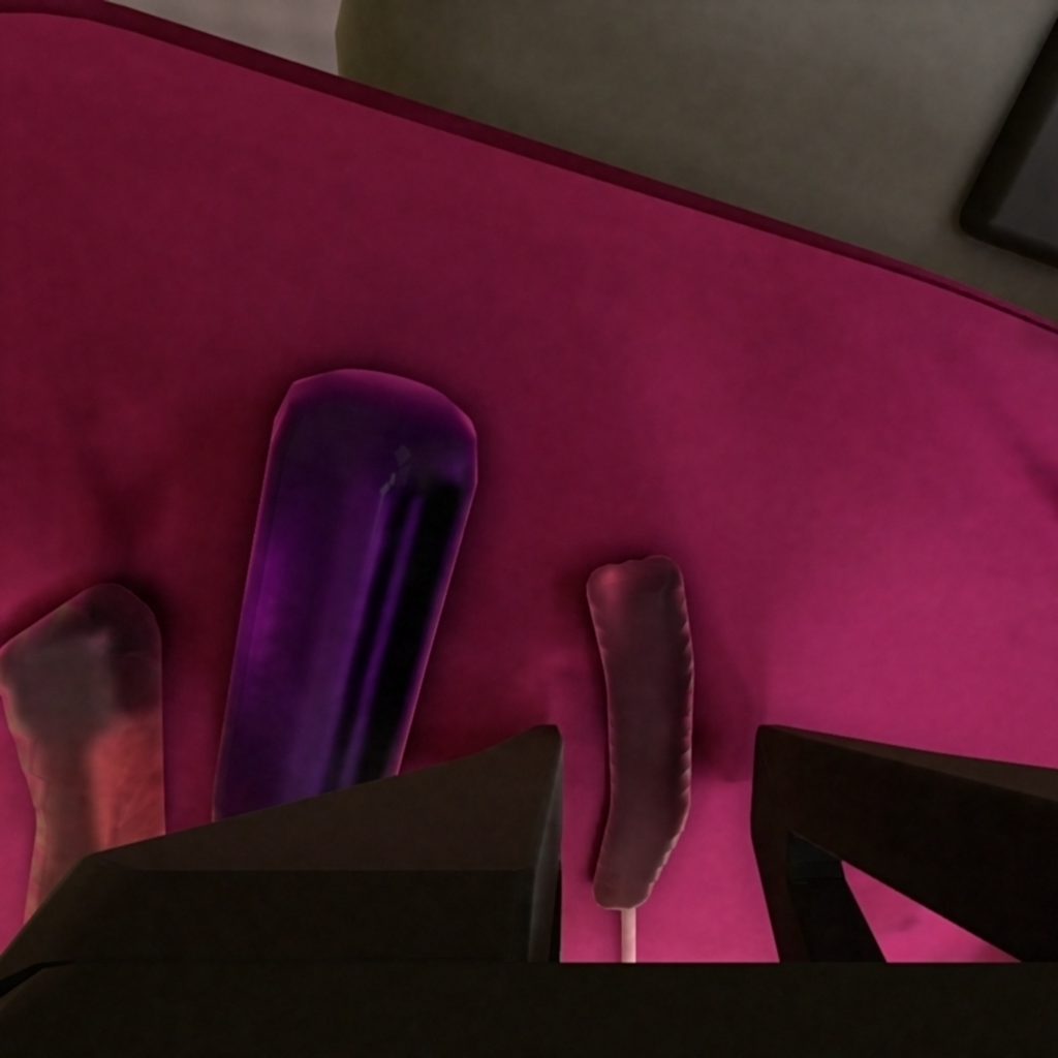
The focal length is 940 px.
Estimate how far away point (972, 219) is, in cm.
19.0
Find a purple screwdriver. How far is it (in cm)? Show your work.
Location: (351, 547)
Endpoints: (245, 588), (438, 621)
Size in pixels = √((438 - 245)² + (621 - 588)²) = 196 px
Physical size ≈ 1.9 cm
Depth = focal length · physical size / size in pixels = 940 · 1.9 / 196 = 9.1 cm
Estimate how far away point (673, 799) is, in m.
0.111
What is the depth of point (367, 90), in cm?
8.5
